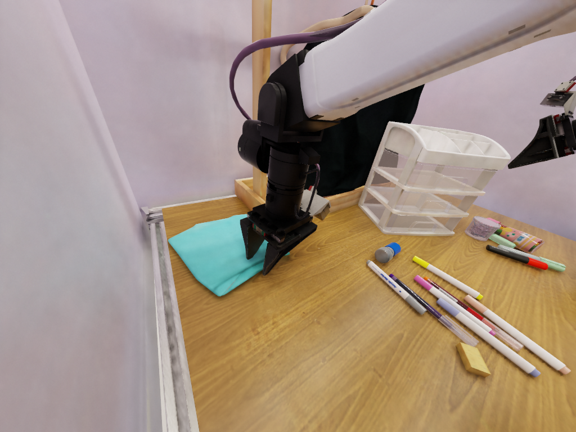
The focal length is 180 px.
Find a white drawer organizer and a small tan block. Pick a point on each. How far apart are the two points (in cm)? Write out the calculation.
White drawer organizer: at (453, 174), depth ≈ 42.3 cm
Small tan block: at (470, 361), depth ≈ 24.2 cm
Difference across the image ≈ 32.7 cm
Depth difference = 42.3 - 24.2 = 18.1 cm
Total distance = sqrt(difference across the image^2 + depth difference^2) = sqrt(32.7^2 + 18.1^2) = 37.4 cm
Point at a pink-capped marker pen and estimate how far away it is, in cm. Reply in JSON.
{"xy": [439, 295], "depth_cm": 33.3}
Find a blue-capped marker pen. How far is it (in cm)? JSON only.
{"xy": [465, 321], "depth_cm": 29.5}
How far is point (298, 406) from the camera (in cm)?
19.7
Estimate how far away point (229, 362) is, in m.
0.222
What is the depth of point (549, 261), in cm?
45.0
